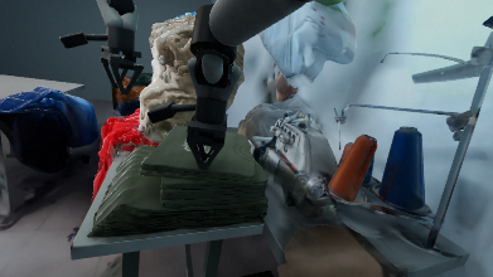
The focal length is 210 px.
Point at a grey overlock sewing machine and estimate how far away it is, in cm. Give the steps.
Location: (299, 155)
Opposite edges: (274, 125), (336, 213)
Span in the image = √((336 − 274)² + (213 − 125)²) = 108 px
Physical span ≈ 33.0 cm
Depth = focal length × physical span ÷ span in the image = 210 × 33.0 ÷ 108 = 64.2 cm
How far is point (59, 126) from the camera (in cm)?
127.4
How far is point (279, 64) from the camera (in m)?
0.787
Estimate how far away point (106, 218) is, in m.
0.414
